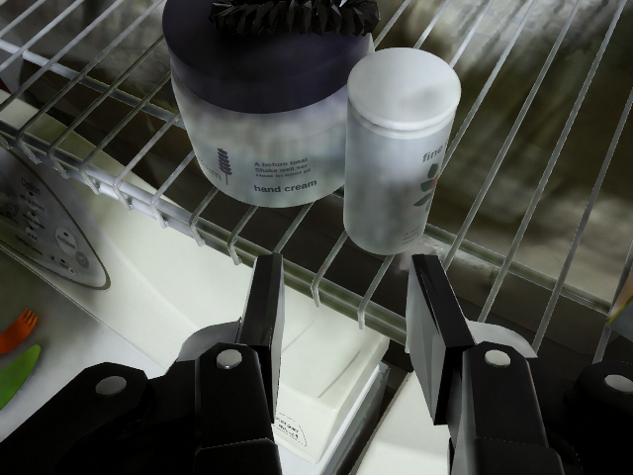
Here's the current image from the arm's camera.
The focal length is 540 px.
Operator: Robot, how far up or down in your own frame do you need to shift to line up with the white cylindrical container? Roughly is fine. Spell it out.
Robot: Two centimetres up
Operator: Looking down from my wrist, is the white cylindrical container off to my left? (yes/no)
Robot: No
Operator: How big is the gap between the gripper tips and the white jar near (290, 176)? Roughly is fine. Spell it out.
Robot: Twelve centimetres
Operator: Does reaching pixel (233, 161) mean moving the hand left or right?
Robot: Left
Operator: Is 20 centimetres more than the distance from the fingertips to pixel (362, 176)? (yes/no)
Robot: Yes
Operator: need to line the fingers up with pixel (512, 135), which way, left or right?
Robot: Right
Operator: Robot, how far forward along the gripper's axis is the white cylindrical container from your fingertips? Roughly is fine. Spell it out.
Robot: Six centimetres
